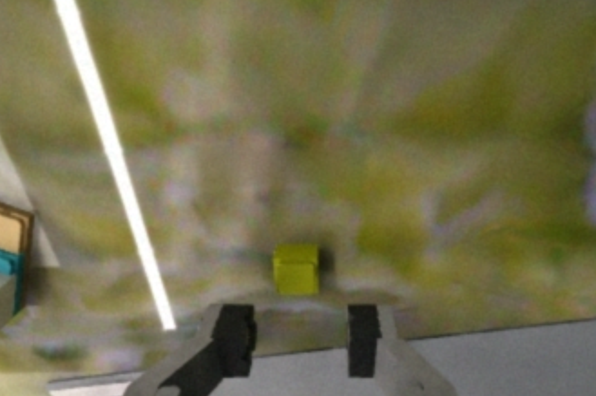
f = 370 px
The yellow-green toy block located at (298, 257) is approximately 1.6 centimetres in width.
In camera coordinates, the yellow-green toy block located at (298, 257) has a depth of 12.9 centimetres.
